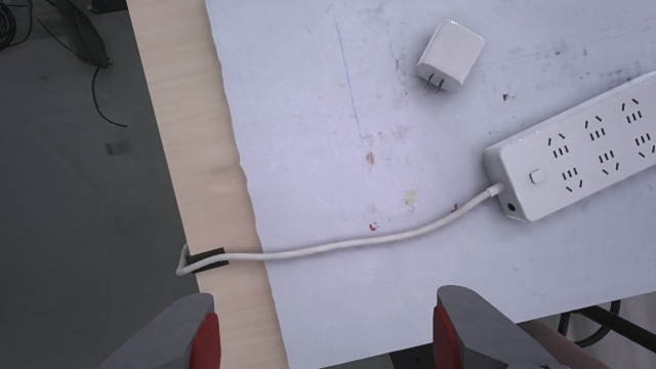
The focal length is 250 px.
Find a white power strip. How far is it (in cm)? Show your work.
Location: (587, 145)
Endpoints: (561, 112), (598, 190)
Apparent size = sqrt((598 - 561)^2 + (190 - 112)^2) = 86 px
Actual size: about 8.8 cm
Distance from the camera = focal length * actual size / apparent size = 250 * 8.8 / 86 = 25.6 cm
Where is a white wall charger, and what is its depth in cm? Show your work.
Location: (453, 67)
Endpoints: (426, 48), (469, 71)
Apparent size = sqrt((469 - 426)^2 + (71 - 48)^2) = 49 px
Actual size: about 4.9 cm
Distance from the camera = focal length * actual size / apparent size = 250 * 4.9 / 49 = 25.0 cm
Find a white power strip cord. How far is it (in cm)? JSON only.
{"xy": [302, 252], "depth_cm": 27.2}
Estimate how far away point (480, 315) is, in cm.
10.4
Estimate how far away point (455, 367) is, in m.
0.09
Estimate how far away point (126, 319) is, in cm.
102.7
